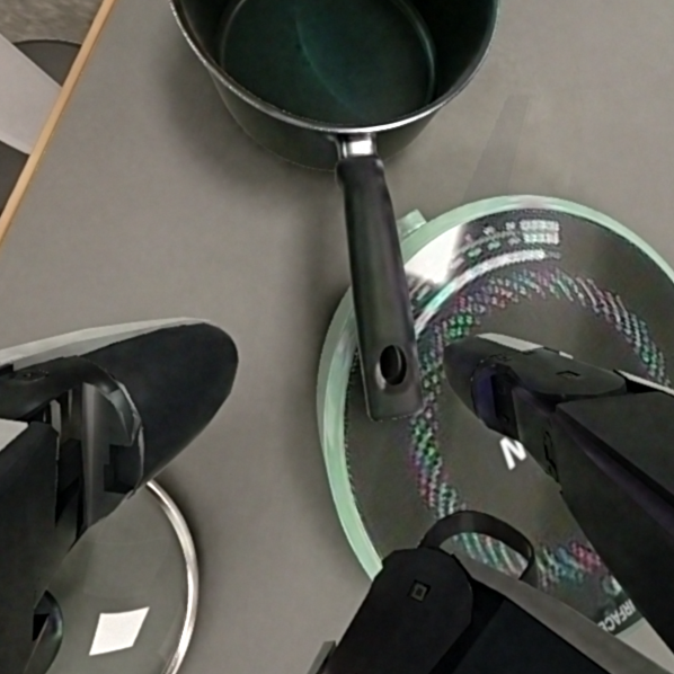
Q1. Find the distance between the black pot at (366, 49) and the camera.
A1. 222 mm.

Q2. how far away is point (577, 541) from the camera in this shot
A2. 219 mm.

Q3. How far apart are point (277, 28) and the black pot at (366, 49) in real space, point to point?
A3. 72 mm.

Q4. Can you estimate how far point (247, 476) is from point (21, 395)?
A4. 230 mm.

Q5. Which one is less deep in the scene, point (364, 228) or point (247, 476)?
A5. Point (364, 228).

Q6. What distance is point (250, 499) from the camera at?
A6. 273 mm.

